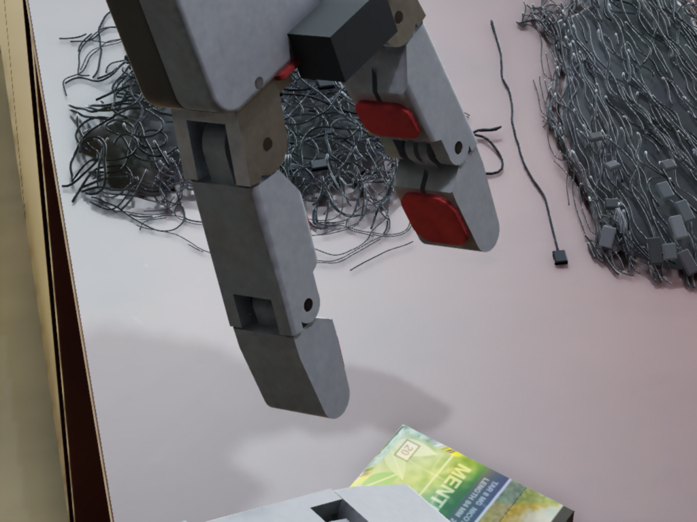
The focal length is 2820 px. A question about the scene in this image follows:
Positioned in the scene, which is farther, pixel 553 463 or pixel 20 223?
pixel 20 223

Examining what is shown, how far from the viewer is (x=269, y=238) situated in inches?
46.55

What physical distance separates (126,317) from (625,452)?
0.858 feet

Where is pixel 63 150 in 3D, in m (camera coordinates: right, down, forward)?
(-0.153, -0.059, 1.511)

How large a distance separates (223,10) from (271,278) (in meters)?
0.12

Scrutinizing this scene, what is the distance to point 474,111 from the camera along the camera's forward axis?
5.043ft

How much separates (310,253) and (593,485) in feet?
0.74

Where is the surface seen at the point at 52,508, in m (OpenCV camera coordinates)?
(-0.246, 0.205, 2.339)

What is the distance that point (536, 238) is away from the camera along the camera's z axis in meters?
1.47

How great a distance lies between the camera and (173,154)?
1.50 metres

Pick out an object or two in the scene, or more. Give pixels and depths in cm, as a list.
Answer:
- small black block [561,257]: 145.4 cm

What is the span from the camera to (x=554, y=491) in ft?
4.42

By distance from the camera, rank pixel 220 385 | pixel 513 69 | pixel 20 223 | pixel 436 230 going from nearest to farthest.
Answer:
pixel 436 230
pixel 220 385
pixel 513 69
pixel 20 223

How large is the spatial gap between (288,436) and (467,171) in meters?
0.17

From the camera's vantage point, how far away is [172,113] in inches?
46.45

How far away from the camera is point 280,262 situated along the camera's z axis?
1189mm

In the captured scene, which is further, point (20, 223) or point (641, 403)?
point (20, 223)

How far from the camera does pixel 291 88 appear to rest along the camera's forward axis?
152.1 cm
